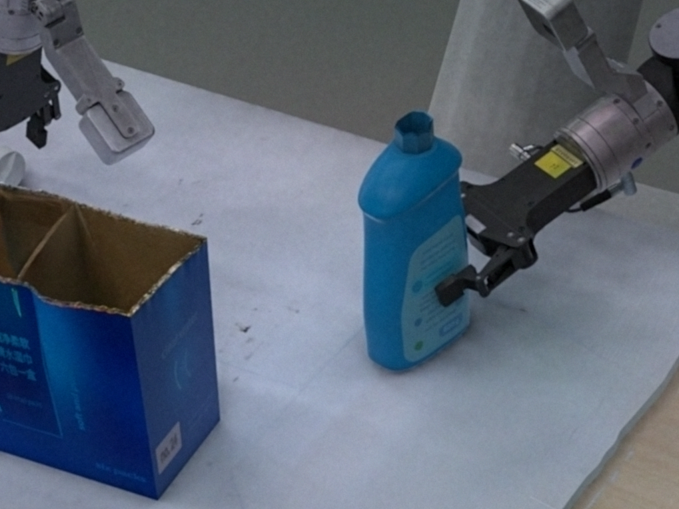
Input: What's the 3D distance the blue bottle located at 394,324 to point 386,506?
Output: 0.5 feet
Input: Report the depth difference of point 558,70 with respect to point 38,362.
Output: 2.0 feet
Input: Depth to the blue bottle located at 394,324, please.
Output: 5.9 feet
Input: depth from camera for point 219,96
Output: 7.0 feet
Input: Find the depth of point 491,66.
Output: 7.6 feet
